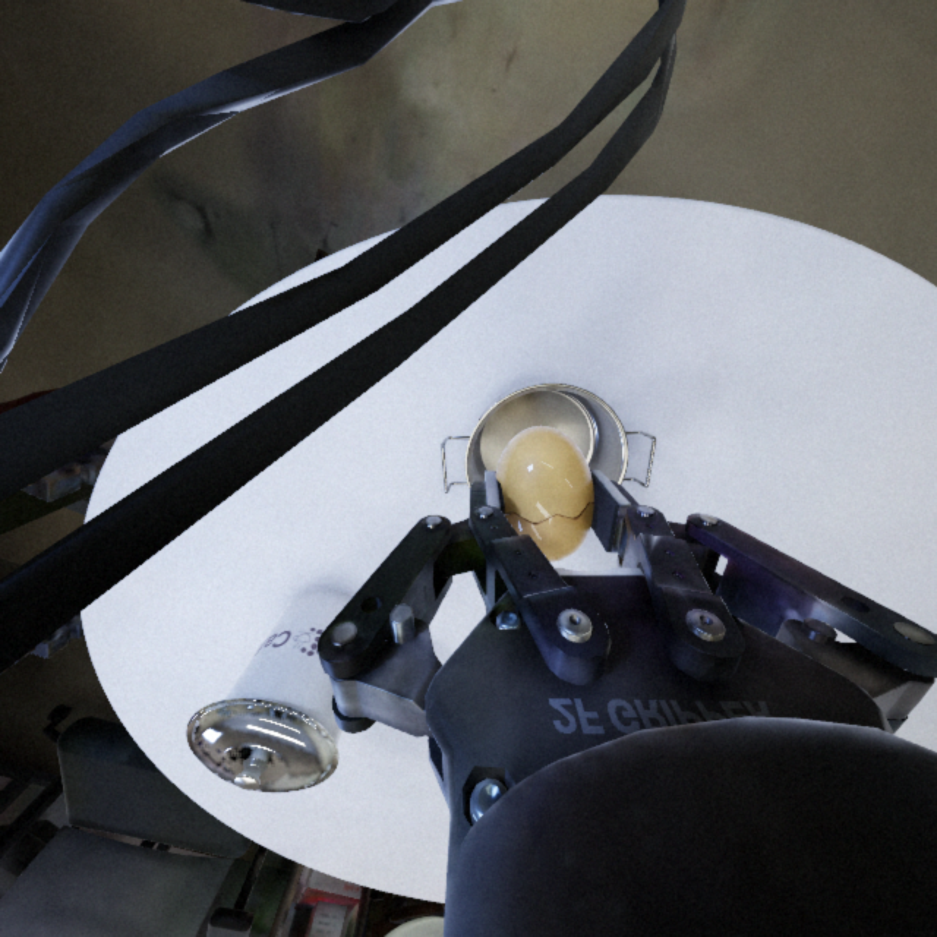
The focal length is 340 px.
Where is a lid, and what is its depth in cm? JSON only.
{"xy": [284, 757], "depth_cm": 20.6}
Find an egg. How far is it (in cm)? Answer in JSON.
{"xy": [558, 467], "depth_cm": 13.5}
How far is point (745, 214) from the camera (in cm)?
18.6
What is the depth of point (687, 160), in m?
0.751
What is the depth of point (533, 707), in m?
0.061
